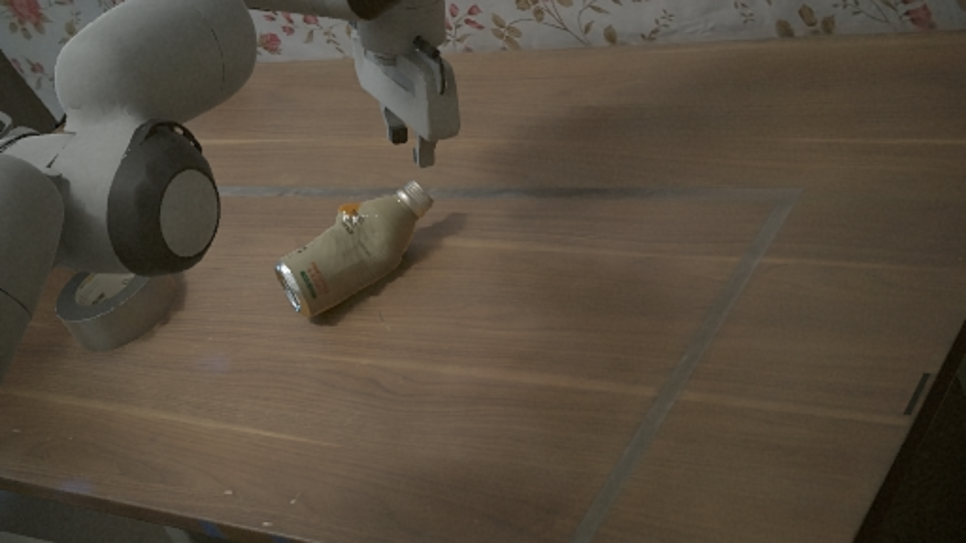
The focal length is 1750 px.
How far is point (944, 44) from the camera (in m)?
1.725
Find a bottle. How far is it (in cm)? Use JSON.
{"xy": [353, 266], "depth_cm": 179.6}
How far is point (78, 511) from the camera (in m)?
3.328
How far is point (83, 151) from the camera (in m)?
1.343
